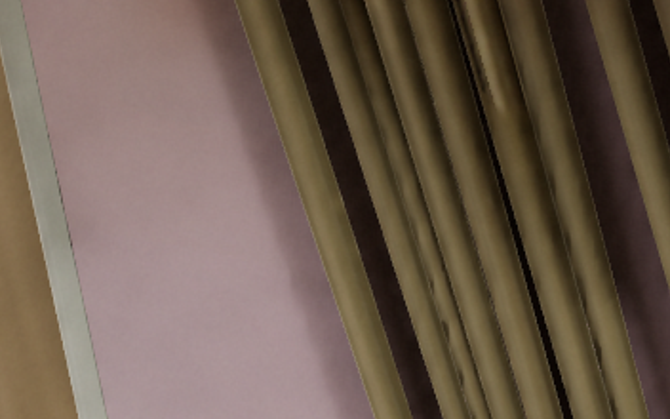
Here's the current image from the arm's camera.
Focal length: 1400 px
Query: So how far away from us is the bamboo rod at 377,379 in this picture?
Result: 7.0 inches
Query: Checking: how far is pixel 240,400 from my camera right now?
Result: 7.3 inches
Query: Depth of pixel 469,19 from the viewer?
Result: 6.5 inches
Query: depth from camera for pixel 233,303
Result: 7.1 inches
Query: depth from camera for pixel 591,362
Result: 7.0 inches
Query: Where along the depth axis is pixel 214,347, counting from the camera?
Result: 7.2 inches
